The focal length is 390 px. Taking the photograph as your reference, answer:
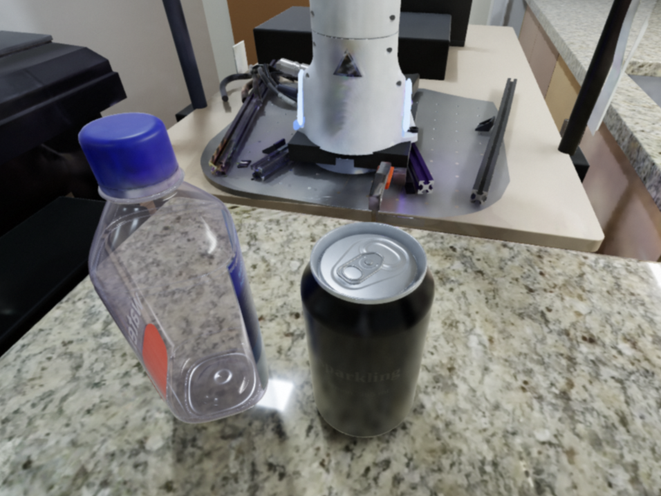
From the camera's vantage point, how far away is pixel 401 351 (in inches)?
6.98

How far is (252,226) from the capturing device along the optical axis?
16.03 inches

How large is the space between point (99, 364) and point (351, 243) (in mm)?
214

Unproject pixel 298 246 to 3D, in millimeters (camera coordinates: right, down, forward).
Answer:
(-29, -1, 380)

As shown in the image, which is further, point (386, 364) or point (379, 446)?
point (379, 446)

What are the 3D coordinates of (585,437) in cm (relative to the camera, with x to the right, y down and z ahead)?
(16.0, 11.8, 22.8)

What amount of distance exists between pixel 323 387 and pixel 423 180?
36.0 centimetres

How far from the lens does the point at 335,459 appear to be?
0.753ft

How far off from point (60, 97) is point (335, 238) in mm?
1477

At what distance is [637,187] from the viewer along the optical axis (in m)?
0.559

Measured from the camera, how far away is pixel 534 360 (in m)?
0.271

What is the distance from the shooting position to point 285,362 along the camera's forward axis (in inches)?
11.12

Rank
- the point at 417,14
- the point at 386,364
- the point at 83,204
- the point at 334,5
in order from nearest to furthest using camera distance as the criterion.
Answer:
the point at 386,364 < the point at 334,5 < the point at 417,14 < the point at 83,204

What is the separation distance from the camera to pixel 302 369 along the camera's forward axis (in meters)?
0.277

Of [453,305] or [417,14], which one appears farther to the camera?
[417,14]

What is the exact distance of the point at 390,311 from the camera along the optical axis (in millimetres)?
164

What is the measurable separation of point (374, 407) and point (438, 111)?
67.4 cm

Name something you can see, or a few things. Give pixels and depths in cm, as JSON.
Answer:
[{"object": "black can", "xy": [361, 291], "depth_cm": 16.9}, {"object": "transparent bottle", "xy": [160, 281], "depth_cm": 16.8}]
